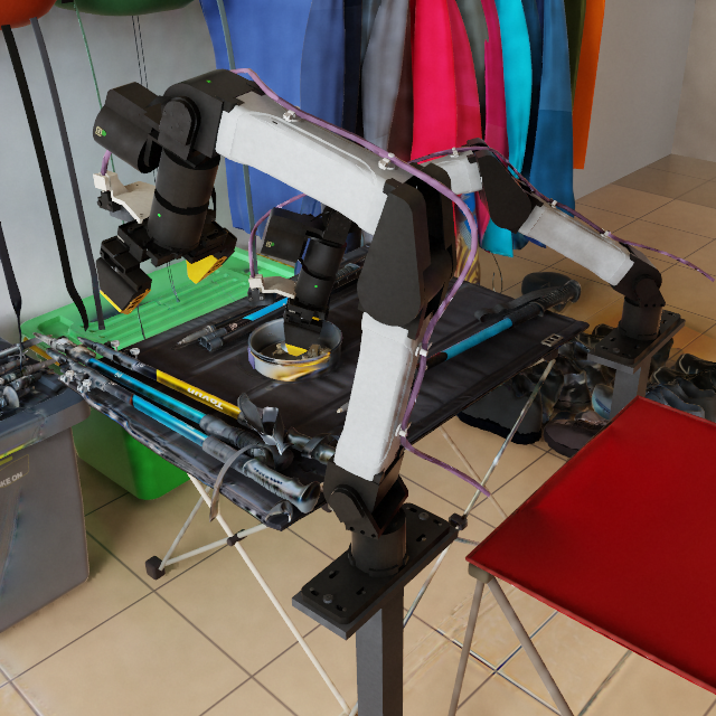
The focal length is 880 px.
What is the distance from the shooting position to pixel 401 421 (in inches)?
35.94

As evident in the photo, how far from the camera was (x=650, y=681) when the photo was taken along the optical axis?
149.8cm

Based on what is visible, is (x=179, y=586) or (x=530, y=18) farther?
(x=530, y=18)

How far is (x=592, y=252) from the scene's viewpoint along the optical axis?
1374 mm

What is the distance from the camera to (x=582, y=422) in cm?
203.6

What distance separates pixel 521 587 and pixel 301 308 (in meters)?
0.546

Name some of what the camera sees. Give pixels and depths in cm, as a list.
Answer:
- red folding furniture [604, 515]: 120.6 cm
- turquoise jacket [514, 19]: 196.2 cm
- pink jacket [497, 115]: 202.3 cm
- yellow trekking pole [124, 361]: 144.0 cm
- blue garment [554, 147]: 208.8 cm

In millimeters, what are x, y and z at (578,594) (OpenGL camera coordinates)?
(269, -288, -1070)

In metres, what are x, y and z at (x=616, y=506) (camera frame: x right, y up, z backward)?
(0.361, -0.206, -1.224)

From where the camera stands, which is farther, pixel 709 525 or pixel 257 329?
pixel 257 329

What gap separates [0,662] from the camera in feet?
5.119

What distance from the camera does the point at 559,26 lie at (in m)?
2.052

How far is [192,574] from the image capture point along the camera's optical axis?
5.719 feet

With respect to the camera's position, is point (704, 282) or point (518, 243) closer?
point (518, 243)

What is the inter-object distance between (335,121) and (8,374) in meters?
0.766

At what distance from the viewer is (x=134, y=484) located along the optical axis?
75.24 inches

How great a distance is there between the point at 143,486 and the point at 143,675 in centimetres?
47.2

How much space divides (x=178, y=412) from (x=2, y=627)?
2.073 feet
